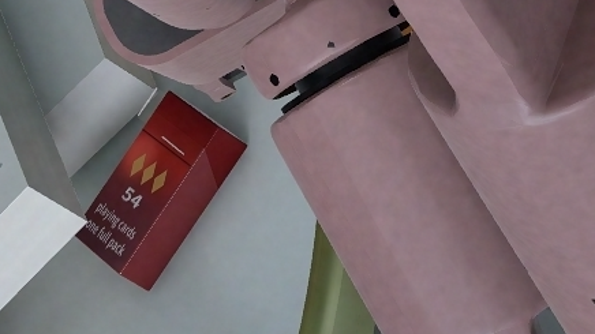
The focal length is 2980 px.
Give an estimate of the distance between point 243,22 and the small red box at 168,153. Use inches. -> 15.1 inches
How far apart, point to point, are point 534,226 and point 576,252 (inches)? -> 0.6 inches
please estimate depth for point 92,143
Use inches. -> 61.1 inches
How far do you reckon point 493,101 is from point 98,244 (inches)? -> 28.8 inches
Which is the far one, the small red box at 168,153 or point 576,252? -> The small red box at 168,153
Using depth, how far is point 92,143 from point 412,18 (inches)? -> 32.2 inches
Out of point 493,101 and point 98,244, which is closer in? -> Point 493,101
